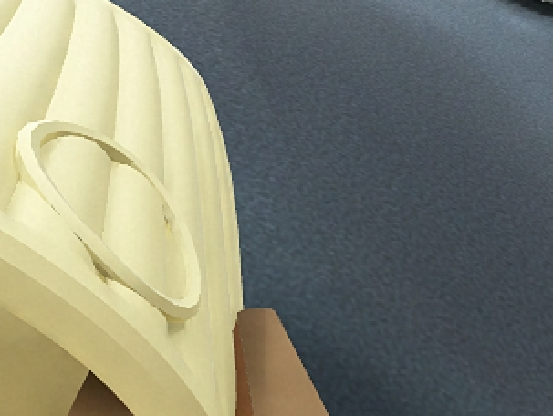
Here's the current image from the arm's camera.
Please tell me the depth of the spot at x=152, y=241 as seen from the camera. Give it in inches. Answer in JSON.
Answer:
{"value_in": 1.8}
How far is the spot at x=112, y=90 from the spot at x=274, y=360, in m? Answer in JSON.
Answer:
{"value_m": 0.036}
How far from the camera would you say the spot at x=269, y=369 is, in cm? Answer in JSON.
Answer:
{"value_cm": 5.2}
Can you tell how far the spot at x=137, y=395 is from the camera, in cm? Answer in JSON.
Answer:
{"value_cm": 3.5}
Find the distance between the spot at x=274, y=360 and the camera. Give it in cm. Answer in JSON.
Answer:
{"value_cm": 5.3}
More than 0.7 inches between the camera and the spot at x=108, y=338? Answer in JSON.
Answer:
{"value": true}
